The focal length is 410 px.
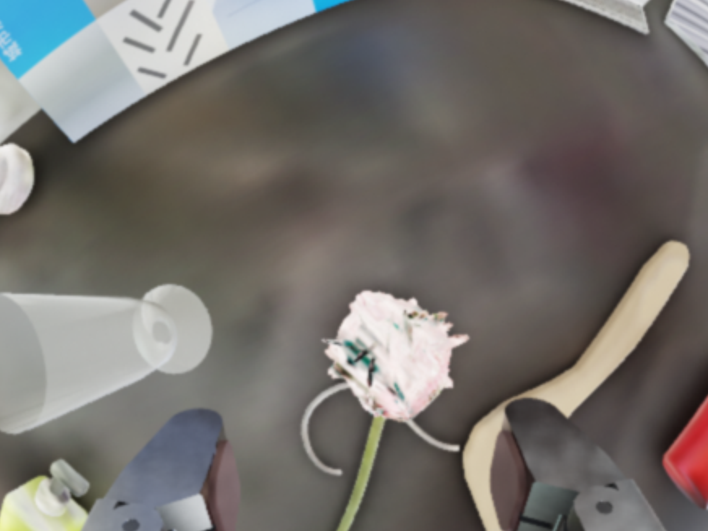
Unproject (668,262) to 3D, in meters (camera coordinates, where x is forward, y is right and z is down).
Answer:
(0.229, 0.217, -0.003)

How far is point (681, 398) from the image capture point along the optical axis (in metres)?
0.233

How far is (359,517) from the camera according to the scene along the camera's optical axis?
22.6 centimetres

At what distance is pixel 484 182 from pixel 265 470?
8.67 inches

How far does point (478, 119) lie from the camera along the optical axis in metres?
0.242

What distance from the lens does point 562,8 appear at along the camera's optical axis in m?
0.249

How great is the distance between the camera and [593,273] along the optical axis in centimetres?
23.7

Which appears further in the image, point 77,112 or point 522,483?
point 77,112

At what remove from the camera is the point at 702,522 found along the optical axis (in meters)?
0.226

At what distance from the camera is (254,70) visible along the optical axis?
0.795ft

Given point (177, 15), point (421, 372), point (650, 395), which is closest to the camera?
point (421, 372)

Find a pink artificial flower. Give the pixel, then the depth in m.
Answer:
[382, 374], 0.180 m

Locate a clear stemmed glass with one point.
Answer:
[103, 345]

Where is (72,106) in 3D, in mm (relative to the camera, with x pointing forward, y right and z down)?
(214, -185, -106)

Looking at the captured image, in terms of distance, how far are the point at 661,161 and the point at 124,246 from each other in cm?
38.1

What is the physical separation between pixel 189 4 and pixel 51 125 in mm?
143

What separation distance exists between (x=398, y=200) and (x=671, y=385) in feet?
0.797

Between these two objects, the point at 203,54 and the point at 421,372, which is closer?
the point at 421,372

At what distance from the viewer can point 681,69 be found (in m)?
0.249
